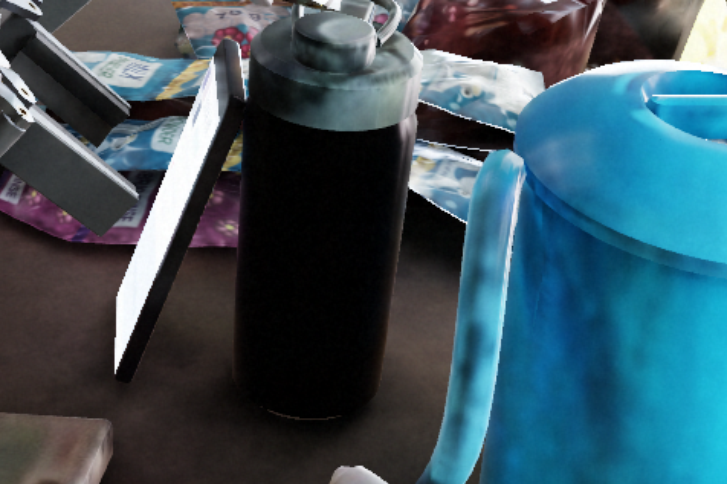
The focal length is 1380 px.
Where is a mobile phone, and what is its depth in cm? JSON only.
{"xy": [177, 200], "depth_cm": 61.5}
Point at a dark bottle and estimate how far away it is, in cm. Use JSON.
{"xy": [324, 255], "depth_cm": 58.4}
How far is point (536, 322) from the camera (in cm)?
50.7
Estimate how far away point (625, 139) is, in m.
0.470
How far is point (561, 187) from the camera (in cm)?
46.8
